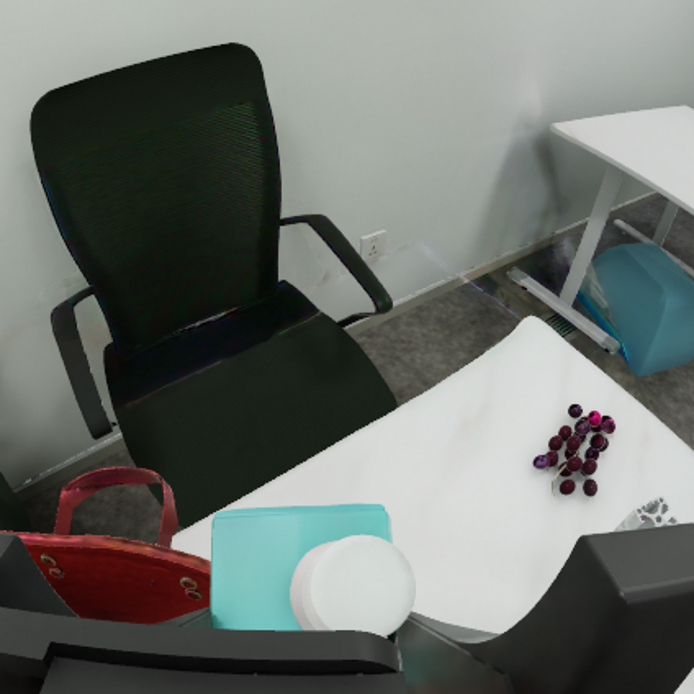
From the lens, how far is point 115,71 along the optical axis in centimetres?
76.9

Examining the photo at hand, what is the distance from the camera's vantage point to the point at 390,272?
169.0cm

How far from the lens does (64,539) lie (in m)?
0.310

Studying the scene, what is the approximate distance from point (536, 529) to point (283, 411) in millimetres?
562

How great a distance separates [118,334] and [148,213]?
245 millimetres

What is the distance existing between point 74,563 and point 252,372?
2.377 feet

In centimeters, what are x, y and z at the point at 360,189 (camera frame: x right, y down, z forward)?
(4.2, -42.2, 138.4)

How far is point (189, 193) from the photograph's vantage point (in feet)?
3.076

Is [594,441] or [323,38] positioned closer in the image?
[594,441]

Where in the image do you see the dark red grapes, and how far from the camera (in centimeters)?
(563, 470), 55.9 centimeters

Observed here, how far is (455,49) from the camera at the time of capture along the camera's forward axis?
126.5cm

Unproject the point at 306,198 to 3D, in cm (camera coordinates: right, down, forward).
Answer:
(-9.5, -37.0, 129.2)

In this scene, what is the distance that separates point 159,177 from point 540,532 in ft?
2.732

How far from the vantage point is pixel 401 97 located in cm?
126.6

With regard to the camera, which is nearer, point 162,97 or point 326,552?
point 326,552

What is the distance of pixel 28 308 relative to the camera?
971 mm

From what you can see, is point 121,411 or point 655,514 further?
point 121,411

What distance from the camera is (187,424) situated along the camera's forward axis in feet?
3.093
